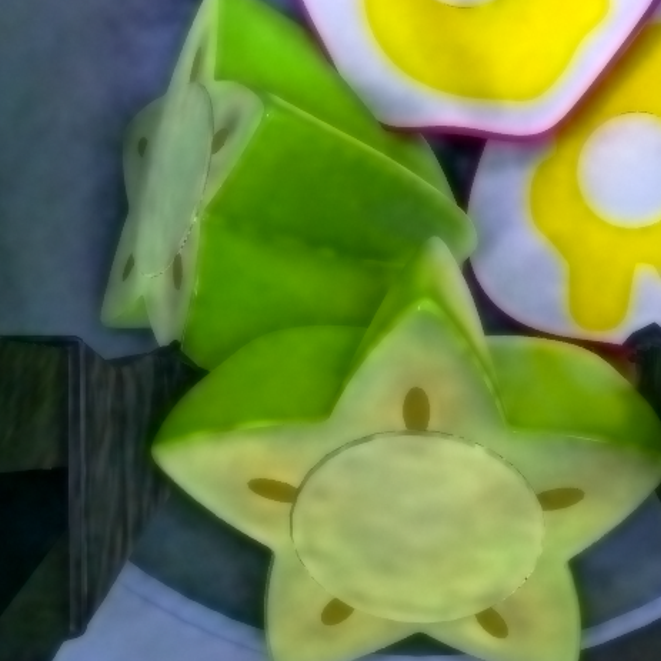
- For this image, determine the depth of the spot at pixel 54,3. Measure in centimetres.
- 13.6 cm
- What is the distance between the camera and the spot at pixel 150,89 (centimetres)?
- 15.9 cm
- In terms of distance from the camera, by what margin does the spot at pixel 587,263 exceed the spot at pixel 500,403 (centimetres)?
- 4.8 cm
